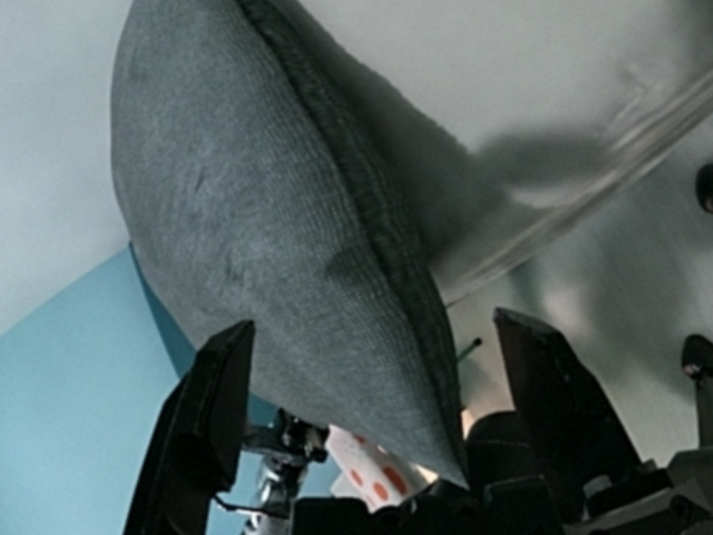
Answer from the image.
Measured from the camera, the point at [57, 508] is 38.8 inches away.
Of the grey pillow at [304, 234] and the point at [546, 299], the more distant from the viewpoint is the point at [546, 299].
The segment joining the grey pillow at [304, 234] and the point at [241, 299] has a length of 1.7 inches.
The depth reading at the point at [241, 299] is 5.9 inches.
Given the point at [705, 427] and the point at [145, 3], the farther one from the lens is the point at [705, 427].
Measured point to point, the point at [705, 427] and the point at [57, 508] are 83.8 inches apart.
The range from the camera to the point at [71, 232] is 44.7 inches.
